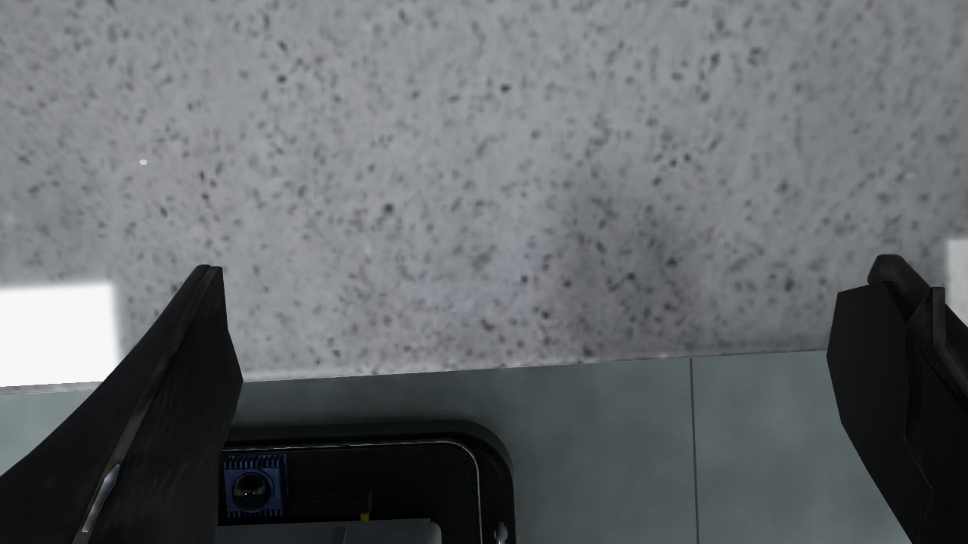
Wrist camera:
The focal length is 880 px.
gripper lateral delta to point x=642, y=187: 1.3 inches to the right
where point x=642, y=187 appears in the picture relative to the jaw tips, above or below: above
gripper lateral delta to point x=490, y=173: 0.3 inches to the left
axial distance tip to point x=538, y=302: 2.5 inches
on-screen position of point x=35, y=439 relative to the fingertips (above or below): below
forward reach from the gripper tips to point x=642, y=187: 3.3 inches
